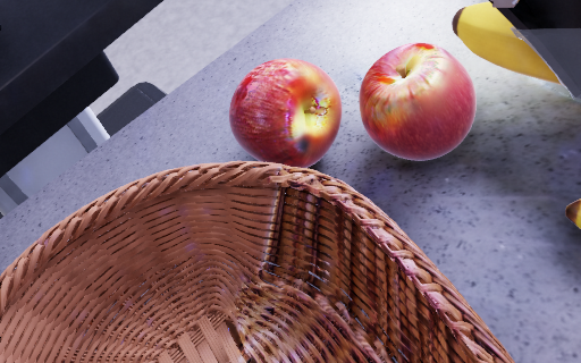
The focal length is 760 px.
(1) Guess how far pixel (87, 82) is from the lens.
Solution: Somewhere near 31.4 inches.
(2) Guess how far the red apple at (291, 115) is from the lens.
Solution: Somewhere near 19.4 inches.
(3) Guess how far pixel (308, 337) is from the lens.
Solution: Somewhere near 18.3 inches.
(4) Guess how far pixel (560, 116) is from the lens.
Solution: Somewhere near 20.4 inches.
(5) Guess how far pixel (335, 98) is from the lens.
Solution: Somewhere near 20.3 inches.
